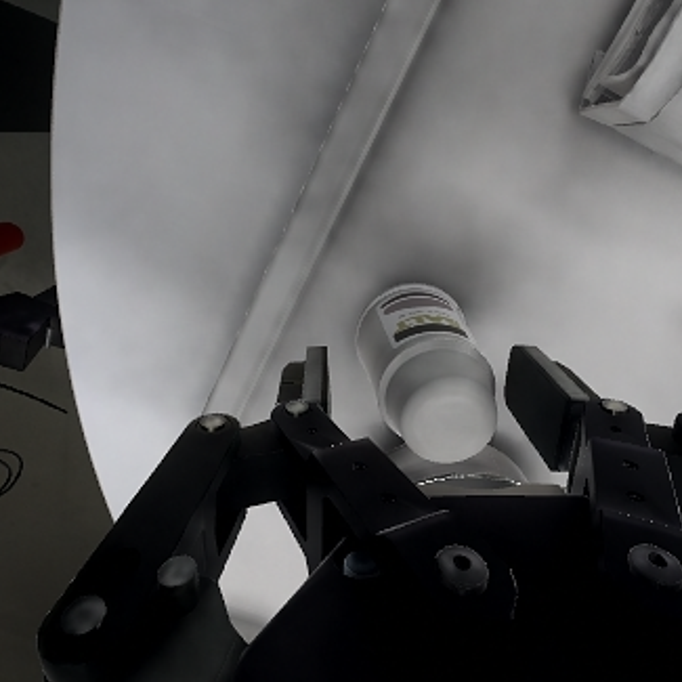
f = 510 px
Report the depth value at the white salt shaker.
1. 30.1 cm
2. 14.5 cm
2
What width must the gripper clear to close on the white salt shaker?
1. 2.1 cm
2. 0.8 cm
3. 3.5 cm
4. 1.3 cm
3
